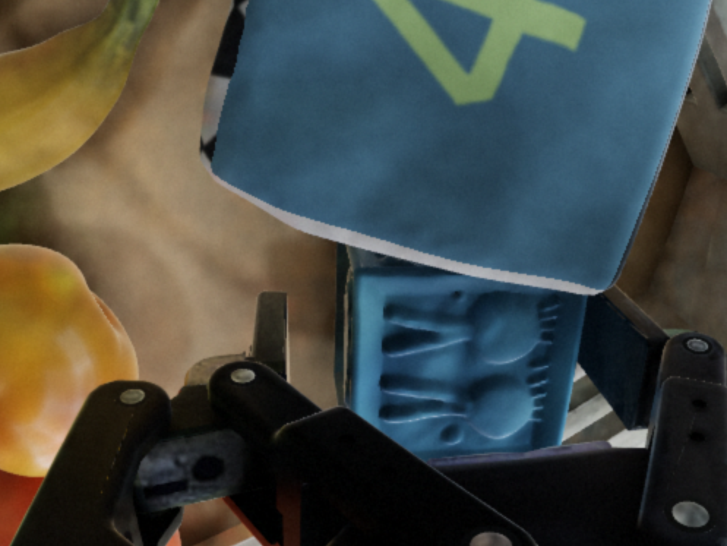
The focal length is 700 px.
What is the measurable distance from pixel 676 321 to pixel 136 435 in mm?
157

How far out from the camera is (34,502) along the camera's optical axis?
0.271 ft

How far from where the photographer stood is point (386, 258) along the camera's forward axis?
0.159m

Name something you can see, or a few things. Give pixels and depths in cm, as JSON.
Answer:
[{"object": "orange fruit", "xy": [29, 394], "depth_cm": 14.3}, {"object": "blue block", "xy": [398, 79], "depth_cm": 11.0}, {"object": "yellow banana", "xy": [22, 120], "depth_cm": 14.7}]

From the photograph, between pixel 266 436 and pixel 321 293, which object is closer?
pixel 266 436

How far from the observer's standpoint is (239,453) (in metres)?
0.116

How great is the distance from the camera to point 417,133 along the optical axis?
0.113 meters

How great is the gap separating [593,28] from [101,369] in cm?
12.7

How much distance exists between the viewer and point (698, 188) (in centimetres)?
19.6

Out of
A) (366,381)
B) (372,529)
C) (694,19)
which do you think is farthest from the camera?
(366,381)

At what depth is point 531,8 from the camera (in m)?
0.105

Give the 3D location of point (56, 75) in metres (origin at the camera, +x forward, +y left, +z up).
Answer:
(0.146, 0.071, 0.045)

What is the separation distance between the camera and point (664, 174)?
0.200m

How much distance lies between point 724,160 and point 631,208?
81 mm

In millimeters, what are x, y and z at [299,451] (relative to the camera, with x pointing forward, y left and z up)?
(93, 8, -24)

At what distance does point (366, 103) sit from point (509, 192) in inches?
1.11

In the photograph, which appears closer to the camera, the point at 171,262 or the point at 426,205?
the point at 426,205

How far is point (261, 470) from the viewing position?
11.9cm
